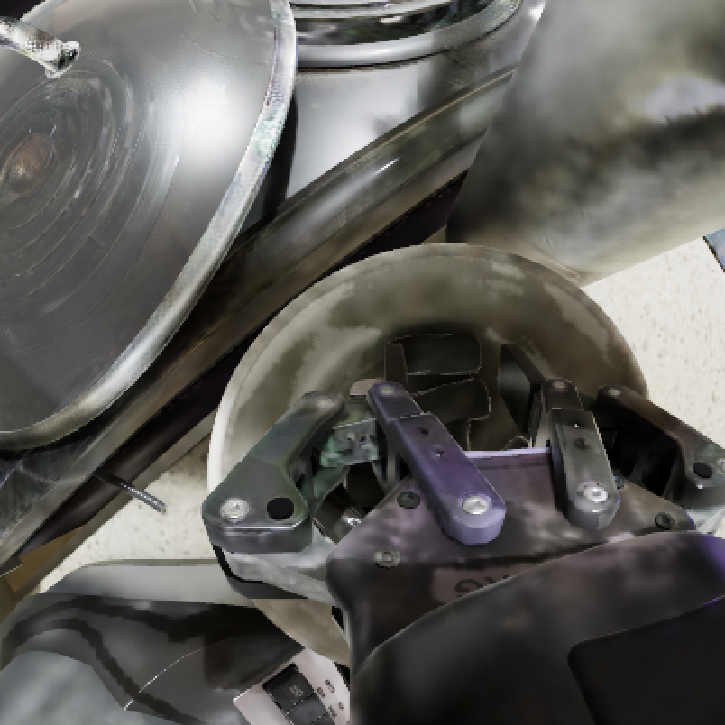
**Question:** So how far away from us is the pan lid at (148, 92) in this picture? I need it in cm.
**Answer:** 12.3 cm

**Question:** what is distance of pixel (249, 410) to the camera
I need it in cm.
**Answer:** 14.3 cm

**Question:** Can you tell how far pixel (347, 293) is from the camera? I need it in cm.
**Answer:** 14.0 cm

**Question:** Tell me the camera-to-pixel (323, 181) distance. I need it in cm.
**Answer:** 15.9 cm

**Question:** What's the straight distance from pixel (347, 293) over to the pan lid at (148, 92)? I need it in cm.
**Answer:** 11.4 cm

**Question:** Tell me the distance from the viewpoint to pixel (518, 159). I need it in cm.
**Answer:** 9.8 cm

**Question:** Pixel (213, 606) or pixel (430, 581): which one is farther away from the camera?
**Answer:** pixel (213, 606)

